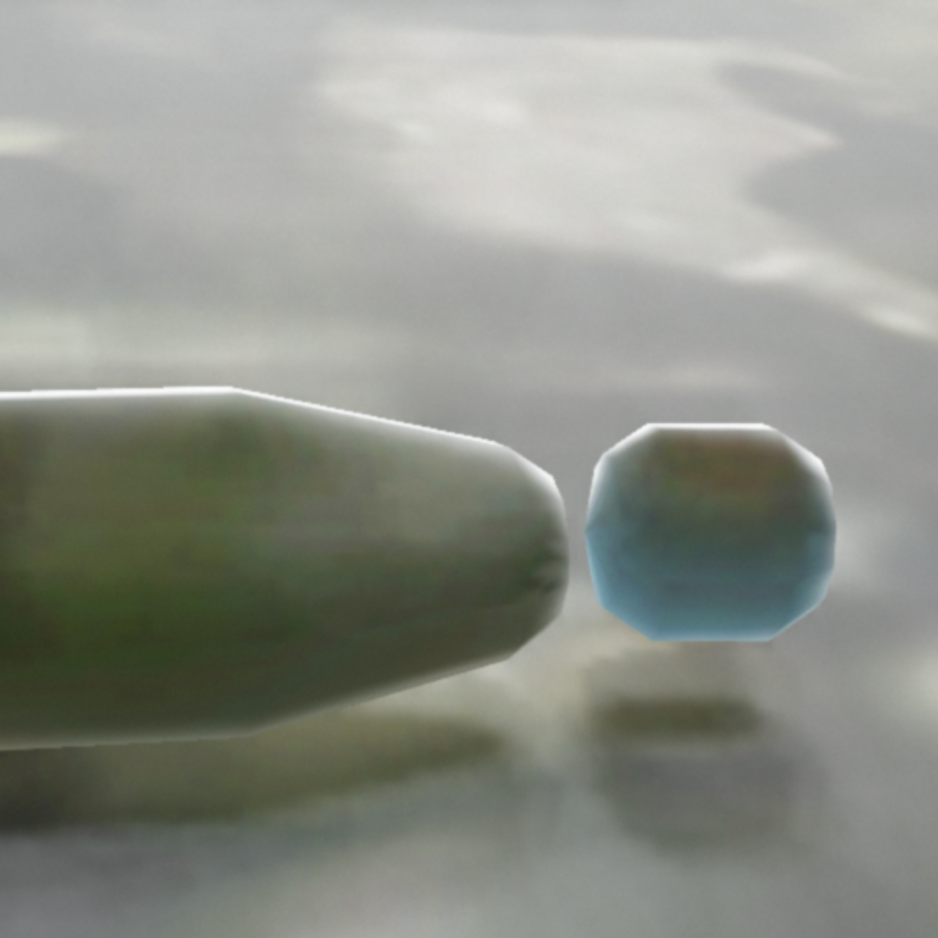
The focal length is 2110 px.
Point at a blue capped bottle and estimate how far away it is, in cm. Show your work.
Position in the image: (32, 531)
Edge pixels: (59, 390), (69, 746)
Size in pixels = √((69 − 59)² + (746 − 390)²) = 356 px
Real size ≈ 4.0 cm
Depth = focal length × real size / size in pixels = 2110 × 4.0 / 356 = 23.7 cm
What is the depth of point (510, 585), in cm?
24.0
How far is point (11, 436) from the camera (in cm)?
23.1
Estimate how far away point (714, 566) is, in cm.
24.4
